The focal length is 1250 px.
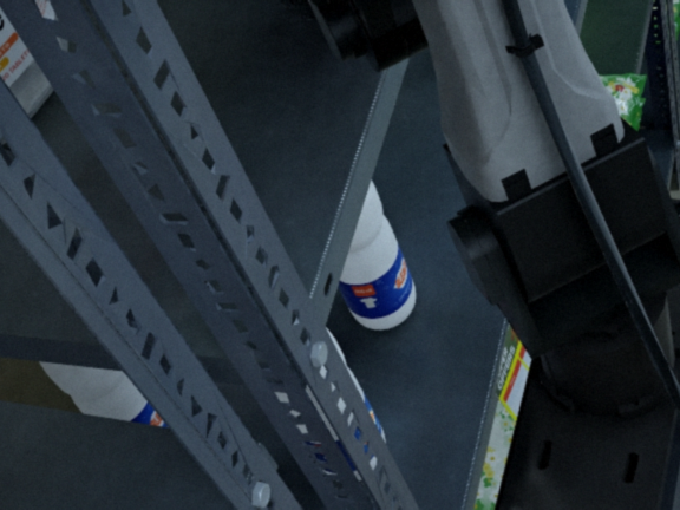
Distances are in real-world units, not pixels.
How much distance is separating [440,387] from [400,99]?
1.163 ft

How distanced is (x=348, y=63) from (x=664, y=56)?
1.326 m

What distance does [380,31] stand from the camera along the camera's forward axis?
0.593 m

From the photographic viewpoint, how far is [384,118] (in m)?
0.803

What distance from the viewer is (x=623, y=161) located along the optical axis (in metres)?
0.498

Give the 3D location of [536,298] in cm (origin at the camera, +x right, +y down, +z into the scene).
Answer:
(8.4, 1.8, 53.2)

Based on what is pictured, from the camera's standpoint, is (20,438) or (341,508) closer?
(20,438)

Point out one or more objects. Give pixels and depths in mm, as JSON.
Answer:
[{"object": "grey slotted rack post", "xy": [180, 142], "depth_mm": 548}]

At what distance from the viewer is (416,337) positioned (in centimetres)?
113.8

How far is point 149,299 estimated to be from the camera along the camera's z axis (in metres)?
0.543

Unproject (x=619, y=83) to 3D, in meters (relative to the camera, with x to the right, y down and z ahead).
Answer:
(0.362, -0.223, 1.621)

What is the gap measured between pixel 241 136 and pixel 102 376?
0.303m

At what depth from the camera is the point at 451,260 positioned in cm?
117.7

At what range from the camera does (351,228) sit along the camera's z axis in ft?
2.497

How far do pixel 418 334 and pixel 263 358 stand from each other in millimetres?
457

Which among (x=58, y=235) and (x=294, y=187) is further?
(x=294, y=187)

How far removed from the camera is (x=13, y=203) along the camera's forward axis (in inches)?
17.60

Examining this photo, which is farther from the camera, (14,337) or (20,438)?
(14,337)
